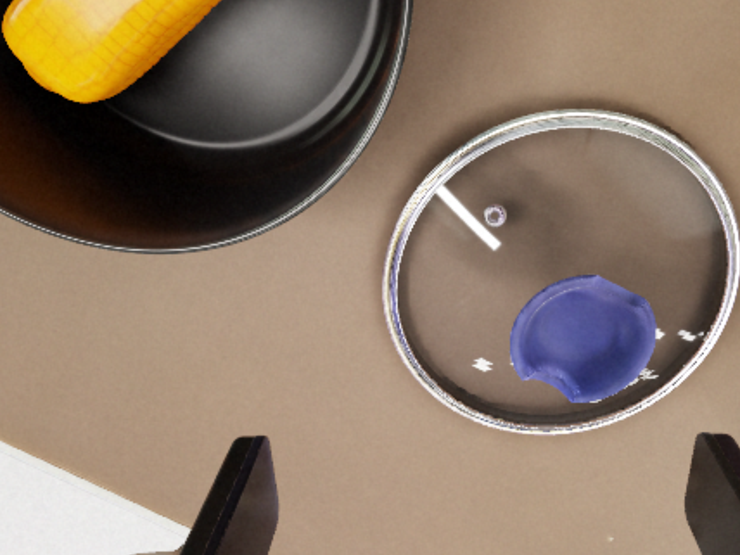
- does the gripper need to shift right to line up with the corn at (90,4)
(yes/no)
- No.
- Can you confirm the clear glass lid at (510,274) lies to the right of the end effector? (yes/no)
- Yes.
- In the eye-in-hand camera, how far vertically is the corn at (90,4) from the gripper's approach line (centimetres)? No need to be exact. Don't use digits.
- Nine centimetres up.
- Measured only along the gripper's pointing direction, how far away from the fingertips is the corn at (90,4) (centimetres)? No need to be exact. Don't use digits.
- Twelve centimetres.
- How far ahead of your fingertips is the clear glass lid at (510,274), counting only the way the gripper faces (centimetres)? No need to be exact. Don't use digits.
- Fifteen centimetres.
